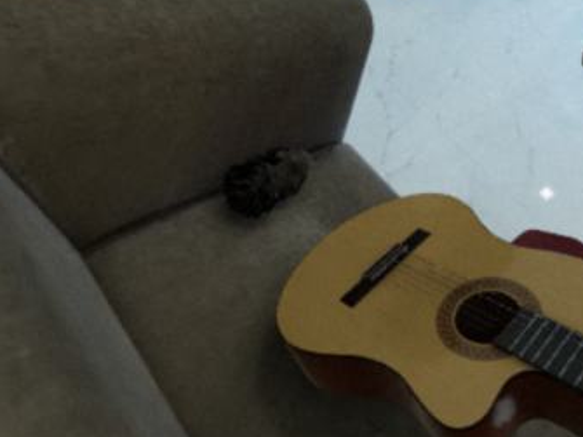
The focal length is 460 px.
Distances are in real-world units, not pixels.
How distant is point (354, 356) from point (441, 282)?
0.509 ft

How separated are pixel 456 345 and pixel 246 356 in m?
0.366

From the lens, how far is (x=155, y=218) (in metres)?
0.909

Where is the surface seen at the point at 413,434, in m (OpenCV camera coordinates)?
(0.198, 0.346, 0.708)

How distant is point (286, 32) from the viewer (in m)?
0.763

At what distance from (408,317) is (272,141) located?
1.607 ft

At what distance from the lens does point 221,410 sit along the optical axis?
0.714 meters

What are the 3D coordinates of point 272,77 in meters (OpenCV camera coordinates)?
(-0.025, -0.241, 0.799)

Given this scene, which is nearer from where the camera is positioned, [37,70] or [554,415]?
[554,415]

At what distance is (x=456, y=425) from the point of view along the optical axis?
17.58 inches

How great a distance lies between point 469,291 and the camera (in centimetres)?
57.1

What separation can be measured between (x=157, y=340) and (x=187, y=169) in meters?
0.289

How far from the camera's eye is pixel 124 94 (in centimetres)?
67.0

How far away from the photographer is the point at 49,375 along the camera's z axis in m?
0.404

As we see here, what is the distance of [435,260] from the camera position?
2.110 ft

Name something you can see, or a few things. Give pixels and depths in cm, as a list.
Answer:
- feather duster (265, 190): 84.3 cm

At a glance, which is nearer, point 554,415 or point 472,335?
point 554,415

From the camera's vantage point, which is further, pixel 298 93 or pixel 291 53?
pixel 298 93
